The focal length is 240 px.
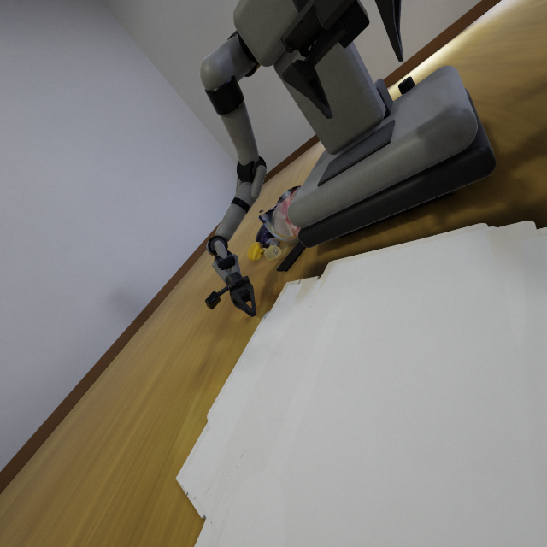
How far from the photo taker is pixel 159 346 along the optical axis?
1.31 metres

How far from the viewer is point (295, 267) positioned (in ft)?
2.89

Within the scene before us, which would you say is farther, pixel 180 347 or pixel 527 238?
pixel 180 347

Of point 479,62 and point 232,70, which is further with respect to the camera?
point 479,62

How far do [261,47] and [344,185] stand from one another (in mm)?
378

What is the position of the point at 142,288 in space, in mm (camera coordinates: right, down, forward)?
(-1152, 131, 2135)

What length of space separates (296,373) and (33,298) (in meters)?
2.04

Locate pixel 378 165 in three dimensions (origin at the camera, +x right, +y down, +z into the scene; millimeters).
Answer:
(234, -242, 544)

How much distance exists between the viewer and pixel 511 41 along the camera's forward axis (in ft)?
3.32

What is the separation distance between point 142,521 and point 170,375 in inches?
18.41

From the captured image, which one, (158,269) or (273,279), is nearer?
(273,279)

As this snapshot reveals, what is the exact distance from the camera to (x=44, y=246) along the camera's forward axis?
176.3 cm

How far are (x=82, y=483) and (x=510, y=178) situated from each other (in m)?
1.48

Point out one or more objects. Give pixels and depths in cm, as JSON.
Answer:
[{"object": "black phone", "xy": [287, 264], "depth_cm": 92.5}, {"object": "white cardboard", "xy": [435, 387], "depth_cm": 31.9}]

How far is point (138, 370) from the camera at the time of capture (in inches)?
49.69

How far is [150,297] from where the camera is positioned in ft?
7.11

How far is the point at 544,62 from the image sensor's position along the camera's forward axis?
28.66 inches

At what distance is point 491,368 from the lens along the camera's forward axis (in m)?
0.29
